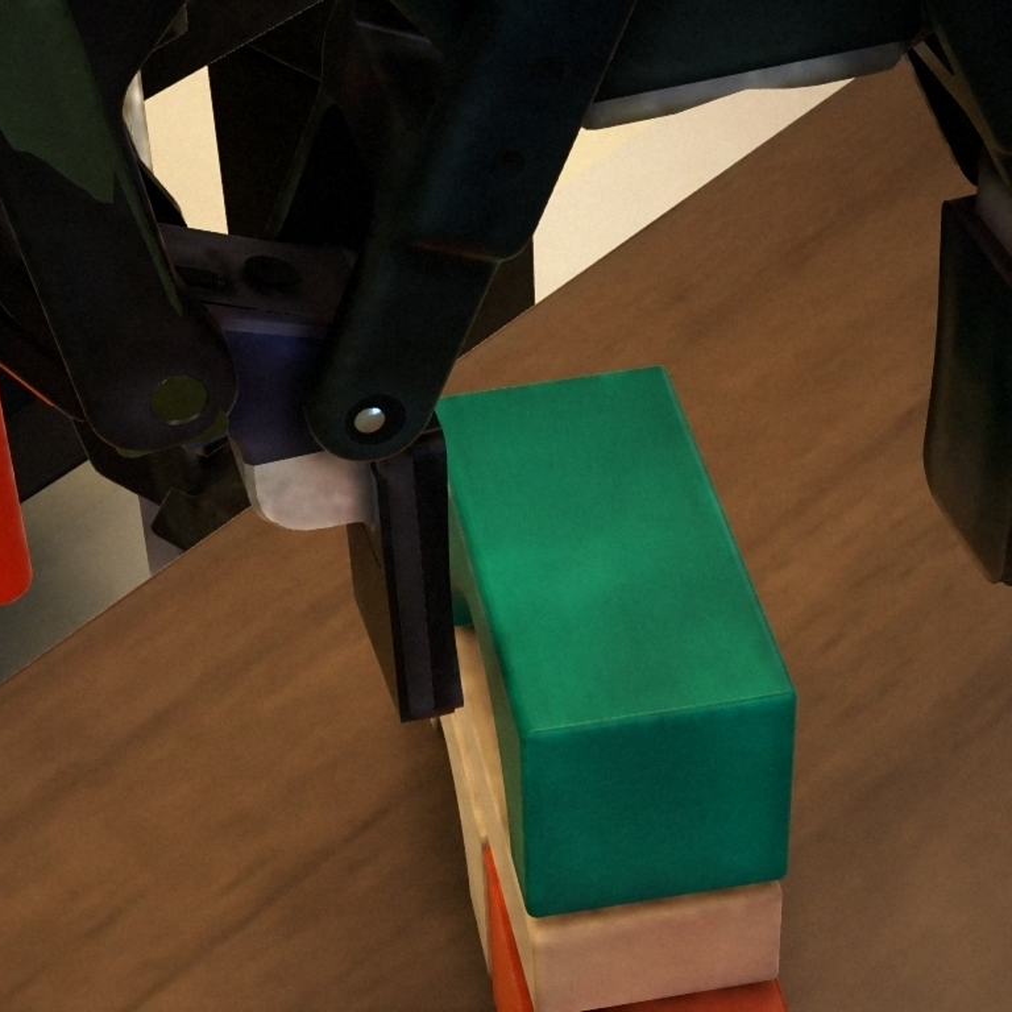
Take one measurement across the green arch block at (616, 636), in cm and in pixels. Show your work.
True size ≈ 3.1 cm
Edge pixels: (482, 658), (764, 614)
Size in the image = √((764 − 482)² + (658 − 614)²) = 285 px
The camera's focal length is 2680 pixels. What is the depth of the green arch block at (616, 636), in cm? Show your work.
Depth = focal length × true size ÷ size in the image = 2680 × 3.1 ÷ 285 = 29.2 cm
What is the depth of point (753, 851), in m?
0.294
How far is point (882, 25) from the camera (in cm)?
23.7
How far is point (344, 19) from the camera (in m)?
0.251
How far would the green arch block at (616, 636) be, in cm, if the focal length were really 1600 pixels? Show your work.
Depth = focal length × true size ÷ size in the image = 1600 × 3.1 ÷ 285 = 17.4 cm
